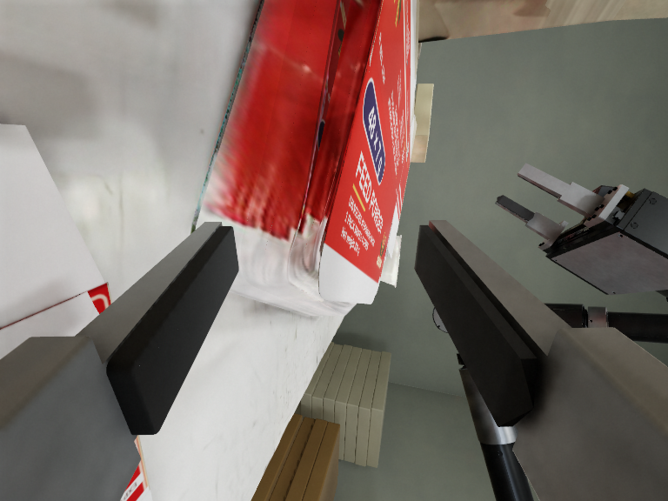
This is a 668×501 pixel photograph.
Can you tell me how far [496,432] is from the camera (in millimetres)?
506

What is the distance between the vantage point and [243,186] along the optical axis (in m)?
0.15

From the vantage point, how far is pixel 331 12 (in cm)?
17.9

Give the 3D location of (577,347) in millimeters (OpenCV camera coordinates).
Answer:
(25, 10, 33)

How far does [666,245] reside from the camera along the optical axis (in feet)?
0.88

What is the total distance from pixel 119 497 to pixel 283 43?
0.646ft

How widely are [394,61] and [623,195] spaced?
0.818 ft

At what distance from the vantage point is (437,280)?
6.5 centimetres

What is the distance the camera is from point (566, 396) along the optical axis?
34 mm

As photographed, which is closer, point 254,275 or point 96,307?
point 96,307

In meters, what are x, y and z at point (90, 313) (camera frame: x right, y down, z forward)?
(-0.074, 0.019, 0.097)

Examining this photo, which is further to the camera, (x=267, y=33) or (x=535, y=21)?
(x=535, y=21)

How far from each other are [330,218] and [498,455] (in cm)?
56.4

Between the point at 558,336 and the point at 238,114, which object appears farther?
the point at 238,114

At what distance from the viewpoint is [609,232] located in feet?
0.96

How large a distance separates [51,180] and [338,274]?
0.378 feet

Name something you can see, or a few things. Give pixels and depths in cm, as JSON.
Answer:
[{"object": "red flat box", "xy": [393, 60], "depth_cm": 19.4}]

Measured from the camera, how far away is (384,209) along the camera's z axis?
0.924 feet
